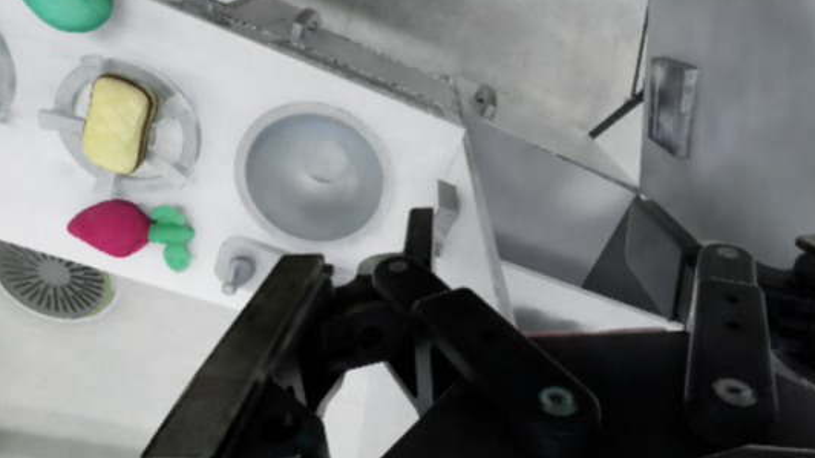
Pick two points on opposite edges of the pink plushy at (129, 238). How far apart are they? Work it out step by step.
Real span: about 5.8 cm
Edges: (125, 257), (137, 205)
Span in pixels = sqrt((137 - 125)^2 + (257 - 205)^2) = 53 px
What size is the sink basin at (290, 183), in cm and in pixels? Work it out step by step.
Real span: about 16.4 cm
Edges: (234, 175), (392, 175)
Span in pixels = 392 - 234 = 158 px
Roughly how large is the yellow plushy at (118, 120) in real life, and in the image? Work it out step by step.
Real span: about 8.5 cm
Edges: (106, 168), (130, 78)
Span in pixels = sqrt((130 - 106)^2 + (168 - 78)^2) = 93 px
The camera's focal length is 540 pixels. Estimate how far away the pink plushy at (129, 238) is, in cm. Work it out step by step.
Distance from the camera = focal length * real span / span in pixels = 540 * 5.8 / 53 = 59.1 cm
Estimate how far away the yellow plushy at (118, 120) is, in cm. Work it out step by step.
Distance from the camera = focal length * real span / span in pixels = 540 * 8.5 / 93 = 49.4 cm
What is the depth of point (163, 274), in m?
0.617
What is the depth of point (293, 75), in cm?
52.9
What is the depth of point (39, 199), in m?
0.568
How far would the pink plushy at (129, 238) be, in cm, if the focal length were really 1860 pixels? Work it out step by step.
Distance from the camera = focal length * real span / span in pixels = 1860 * 5.8 / 53 = 203.5 cm
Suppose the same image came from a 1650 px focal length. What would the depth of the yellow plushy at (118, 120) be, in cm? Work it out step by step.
Distance from the camera = focal length * real span / span in pixels = 1650 * 8.5 / 93 = 150.8 cm
